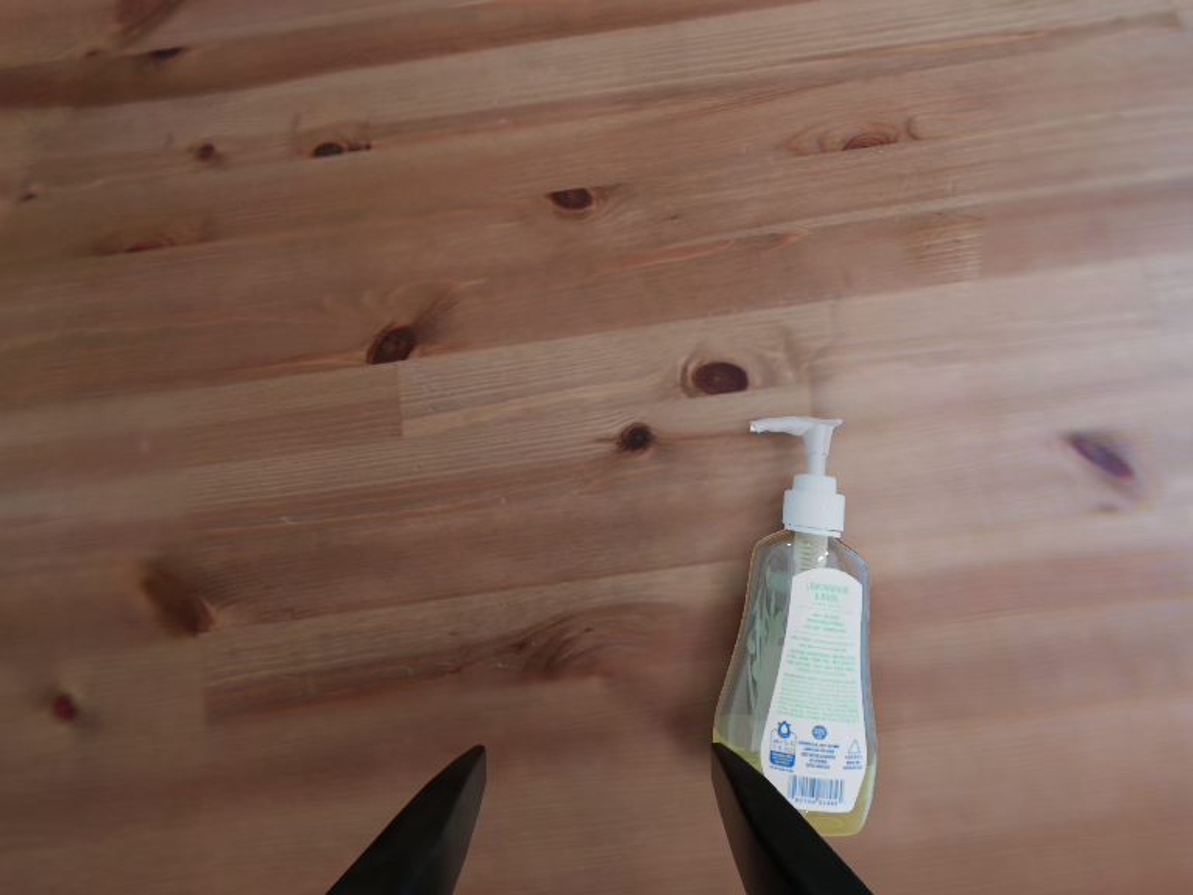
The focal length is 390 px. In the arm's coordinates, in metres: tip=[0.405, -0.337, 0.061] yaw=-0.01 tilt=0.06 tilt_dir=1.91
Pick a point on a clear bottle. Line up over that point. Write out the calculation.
Clear bottle: at (822, 734)
Going straight down, the gripper lands at: (600, 655)
Gap right in the picture ≈ 0.099 m
Gap up in the picture ≈ -0.017 m
Picture right, in the arm's axes = (cos(yaw), sin(yaw)) = (cos(-0.01), sin(-0.01)) = (1.000, -0.010)
Picture up, in the arm's axes = (-sin(yaw), cos(yaw)) = (0.010, 1.000)
Move = gap right × picture right + gap up × picture up = 0.099 × (1.000, -0.010) + (-0.017) × (0.010, 1.000) = (0.099, -0.018) m
Goal = tip + move = (0.405, -0.337) + (0.099, -0.018) = (0.504, -0.355) m
Distance to move = √(0.099² + (-0.018)²) = 0.101 m
Lined up to begin with (within 0.02 m)? 0.101 ≥ 0.02, so no
